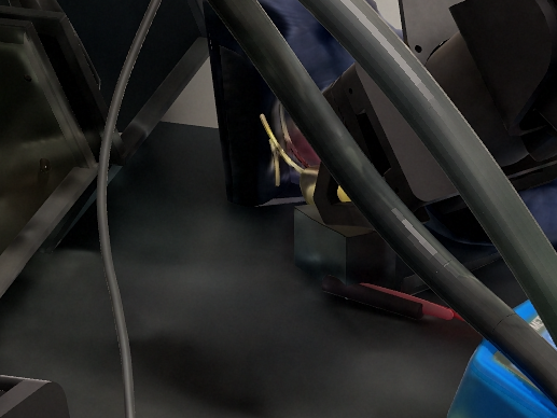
Looking at this photo, what's the depth of the spot at pixel (114,39)? [inches] Around 46.2 inches.
what is distance of the spot at pixel (17,214) to the camera
[inches] 41.0 inches from the camera.
Work out how far the spot at pixel (191,218) is from the camera's viewpoint. [inches] About 43.8 inches from the camera.
Estimate the distance from the camera to the spot at pixel (543,45). [inches] Around 33.4 inches.
